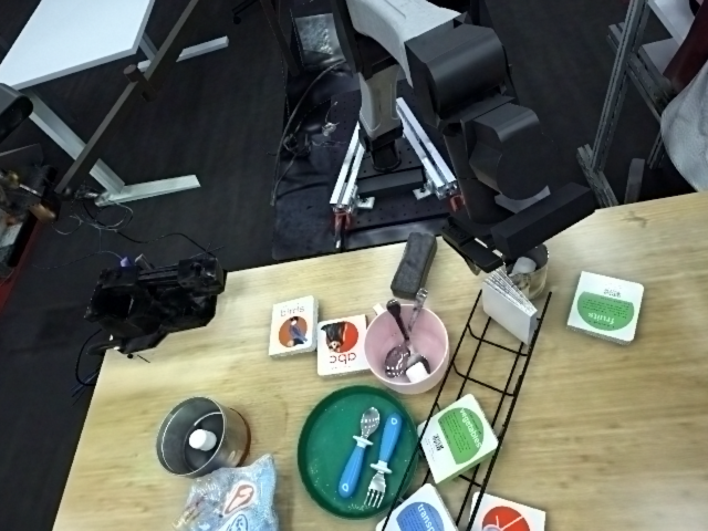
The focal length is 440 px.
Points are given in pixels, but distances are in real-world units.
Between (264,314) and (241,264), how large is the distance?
113.2cm

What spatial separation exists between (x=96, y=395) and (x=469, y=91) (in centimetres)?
84.7

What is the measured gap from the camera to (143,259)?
1058mm

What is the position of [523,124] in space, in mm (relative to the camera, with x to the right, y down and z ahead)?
(135, -112, 351)

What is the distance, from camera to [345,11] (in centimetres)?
54.6

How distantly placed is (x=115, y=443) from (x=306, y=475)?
1.212 ft

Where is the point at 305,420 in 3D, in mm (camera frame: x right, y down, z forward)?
(-75, 243, 695)

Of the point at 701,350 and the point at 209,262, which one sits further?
the point at 209,262

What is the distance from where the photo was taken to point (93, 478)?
76.2cm

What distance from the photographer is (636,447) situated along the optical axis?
58.2 cm

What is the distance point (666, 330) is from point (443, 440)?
14.52 inches

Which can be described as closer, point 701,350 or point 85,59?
point 701,350

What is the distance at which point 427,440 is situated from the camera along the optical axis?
0.635 metres

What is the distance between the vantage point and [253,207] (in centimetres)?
209.8

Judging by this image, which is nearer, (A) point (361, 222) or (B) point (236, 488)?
(B) point (236, 488)

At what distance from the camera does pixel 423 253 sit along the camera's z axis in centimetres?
79.2

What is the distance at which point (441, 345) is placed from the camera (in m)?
0.708
